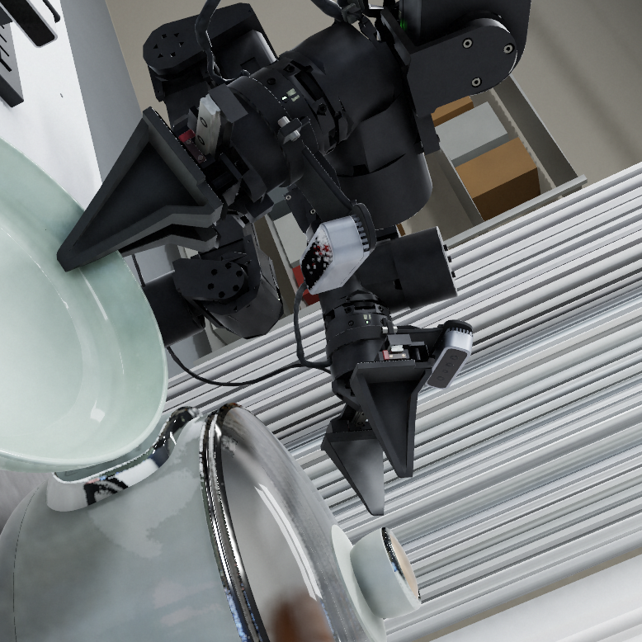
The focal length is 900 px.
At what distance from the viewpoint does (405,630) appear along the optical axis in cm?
163.9

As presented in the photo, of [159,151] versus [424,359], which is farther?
[424,359]

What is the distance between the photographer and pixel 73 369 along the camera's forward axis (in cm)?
40.1

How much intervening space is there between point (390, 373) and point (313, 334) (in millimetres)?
1317

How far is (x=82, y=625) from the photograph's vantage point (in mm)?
394

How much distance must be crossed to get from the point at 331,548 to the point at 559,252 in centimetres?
150.2

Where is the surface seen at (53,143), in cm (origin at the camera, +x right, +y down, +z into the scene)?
(-25.7, -17.1, 86.0)

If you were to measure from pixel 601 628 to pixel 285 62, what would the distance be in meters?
1.258

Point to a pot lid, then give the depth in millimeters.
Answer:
[332,618], 429 millimeters

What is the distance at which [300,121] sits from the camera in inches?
17.85

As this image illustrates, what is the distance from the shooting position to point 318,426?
186.3 centimetres

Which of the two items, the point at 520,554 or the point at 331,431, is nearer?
the point at 331,431

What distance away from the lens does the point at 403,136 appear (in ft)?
1.636

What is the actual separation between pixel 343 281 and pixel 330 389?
1396mm

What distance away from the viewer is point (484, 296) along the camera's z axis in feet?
6.154

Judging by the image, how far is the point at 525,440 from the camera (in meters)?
1.719

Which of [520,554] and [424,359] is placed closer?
[424,359]

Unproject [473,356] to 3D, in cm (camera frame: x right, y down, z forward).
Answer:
(30.9, 7.1, 182.4)
